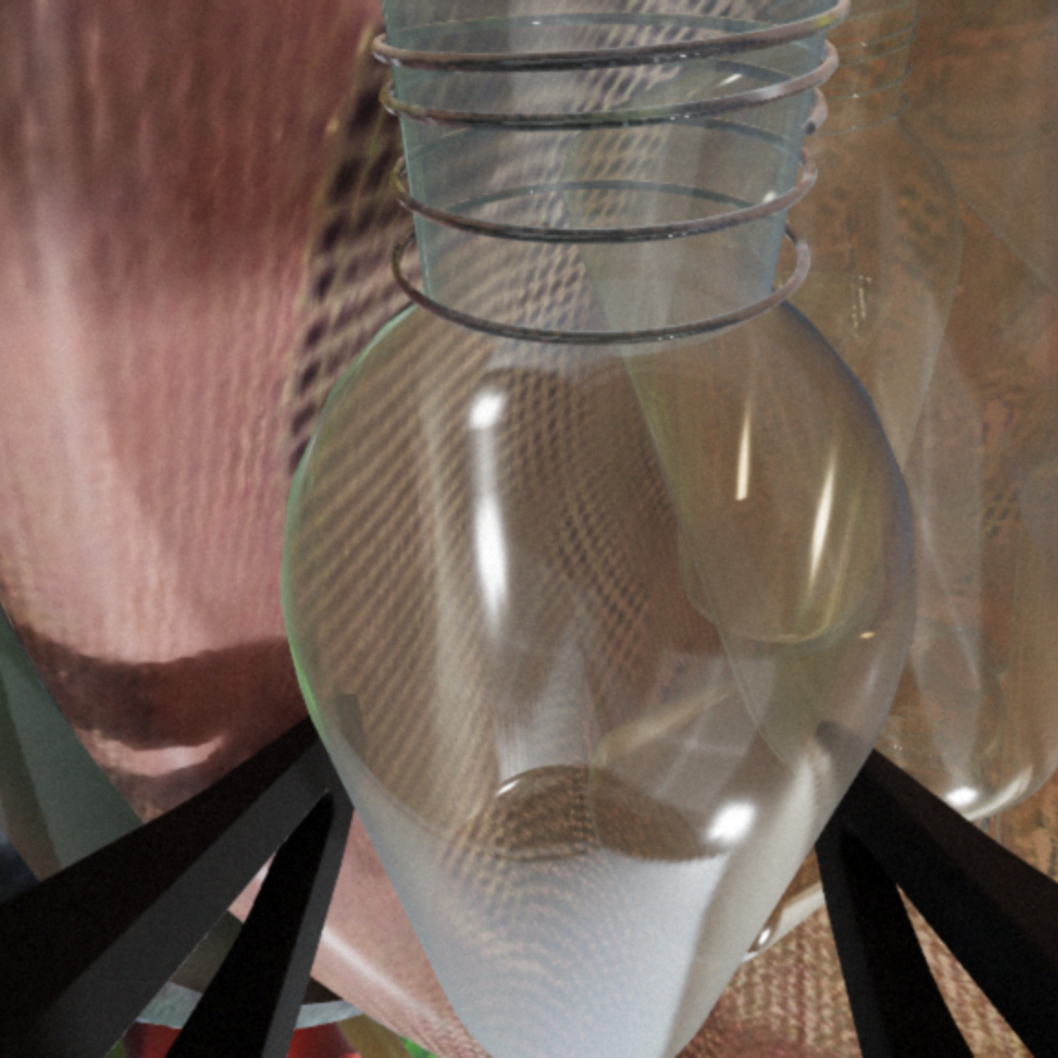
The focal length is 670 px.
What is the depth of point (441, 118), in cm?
3.4
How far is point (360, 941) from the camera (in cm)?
13.3
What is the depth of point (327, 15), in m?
0.04
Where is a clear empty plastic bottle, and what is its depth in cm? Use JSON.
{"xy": [526, 483], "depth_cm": 4.1}
